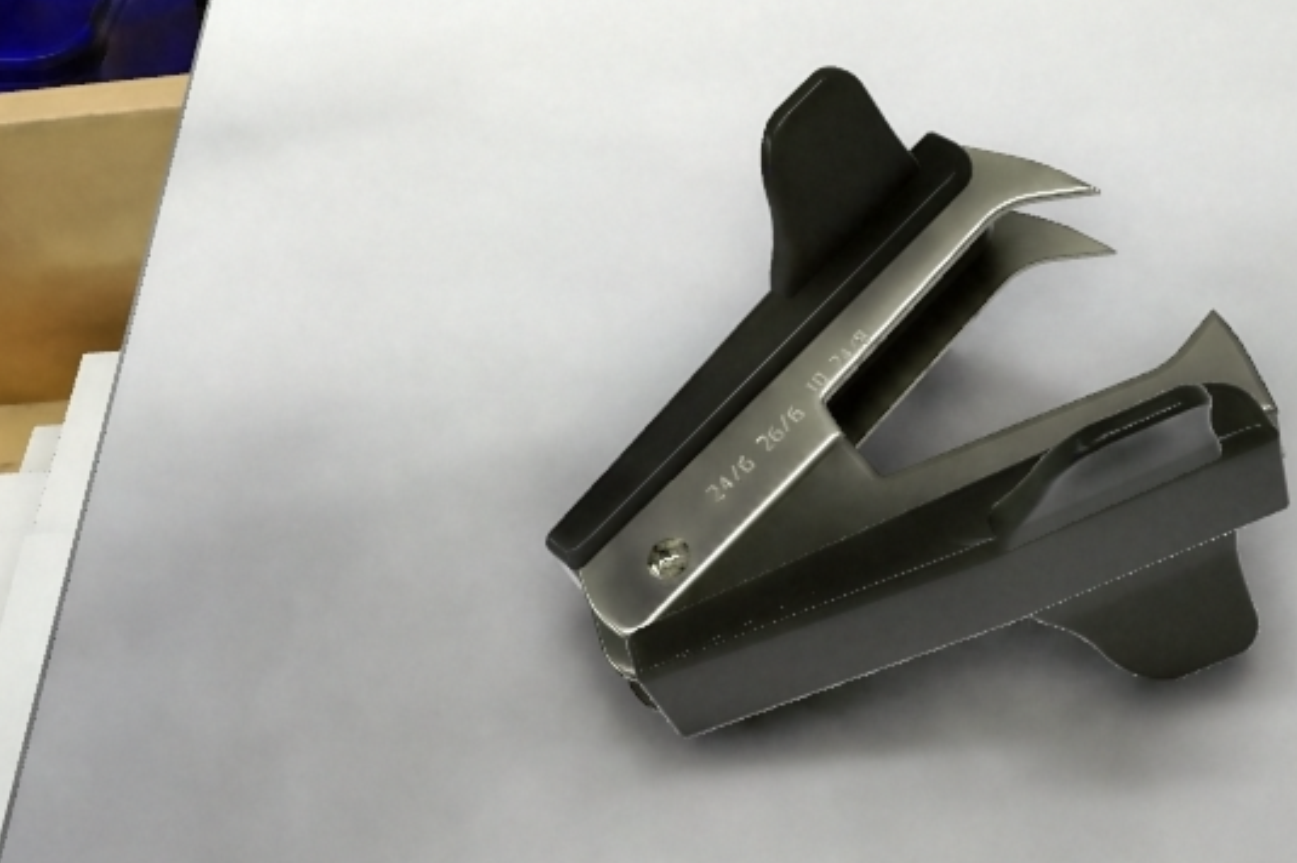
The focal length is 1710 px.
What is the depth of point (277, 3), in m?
0.241
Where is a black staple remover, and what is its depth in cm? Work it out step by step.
Location: (776, 602)
Endpoints: (703, 363), (1245, 651)
Apparent size = sqrt((1245 - 703)^2 + (651 - 363)^2) = 614 px
Physical size ≈ 5.0 cm
Distance from the camera = focal length * physical size / apparent size = 1710 * 5.0 / 614 = 13.9 cm
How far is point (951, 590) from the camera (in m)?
0.131
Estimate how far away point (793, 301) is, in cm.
15.0
